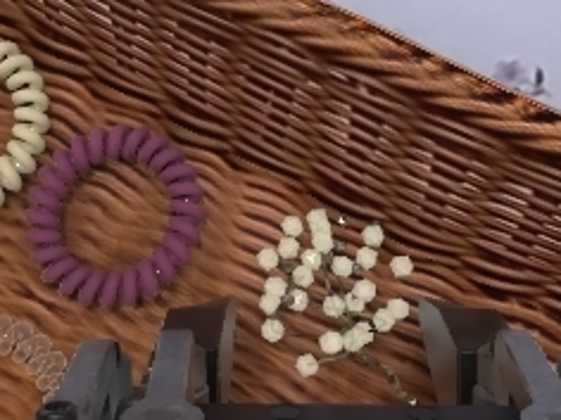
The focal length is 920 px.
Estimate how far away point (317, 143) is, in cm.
24.5
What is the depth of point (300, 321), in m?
0.25
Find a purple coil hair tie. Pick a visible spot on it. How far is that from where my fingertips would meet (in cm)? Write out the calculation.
Where the fingertips would meet: pixel (325, 304), depth ≈ 23.1 cm
Purple coil hair tie: pixel (89, 285), depth ≈ 24.6 cm
Forward = object depth − fingertip depth = 24.6 − 23.1 = 1.5 cm
Right of the fingertips ≈ -6.2 cm
Down from the fingertips ≈ -0.2 cm
Straight-line distance = √(forward² + right² + down²) = √(1.5² + (-6.2)² + (-0.2)²) = 6.4 cm
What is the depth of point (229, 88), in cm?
24.6
